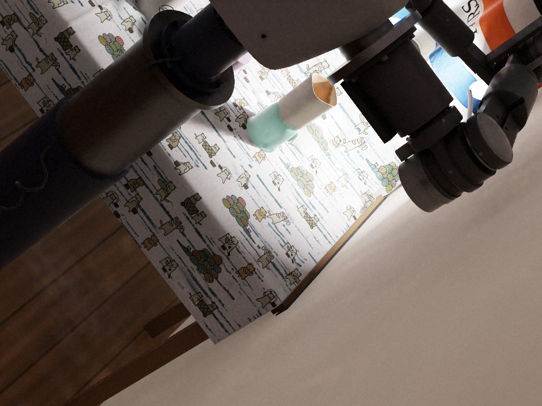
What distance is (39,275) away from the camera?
10.405 feet

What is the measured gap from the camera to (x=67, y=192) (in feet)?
7.649

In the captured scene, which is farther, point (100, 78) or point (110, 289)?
point (110, 289)

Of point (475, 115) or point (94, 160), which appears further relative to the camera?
point (94, 160)

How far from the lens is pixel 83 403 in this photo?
293.9cm

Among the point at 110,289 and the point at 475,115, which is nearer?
the point at 475,115

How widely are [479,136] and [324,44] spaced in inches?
10.76

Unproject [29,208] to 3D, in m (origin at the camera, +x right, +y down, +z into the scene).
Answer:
(-0.439, 0.010, 2.375)

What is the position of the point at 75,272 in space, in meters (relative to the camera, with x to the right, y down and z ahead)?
(-0.487, 0.173, 3.258)

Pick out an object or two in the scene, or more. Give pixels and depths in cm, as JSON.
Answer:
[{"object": "beige cup", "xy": [319, 93], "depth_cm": 269.7}, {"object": "green mug", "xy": [268, 136], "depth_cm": 270.5}]

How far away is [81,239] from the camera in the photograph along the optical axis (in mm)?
3324

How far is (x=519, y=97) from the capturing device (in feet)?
6.891

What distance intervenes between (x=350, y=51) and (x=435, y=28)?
0.330 metres

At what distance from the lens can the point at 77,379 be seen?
3.102 metres

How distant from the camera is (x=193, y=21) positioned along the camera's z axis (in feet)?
6.963

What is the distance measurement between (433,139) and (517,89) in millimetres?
214

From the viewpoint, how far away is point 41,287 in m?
3.157

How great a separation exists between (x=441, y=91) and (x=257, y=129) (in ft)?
2.510
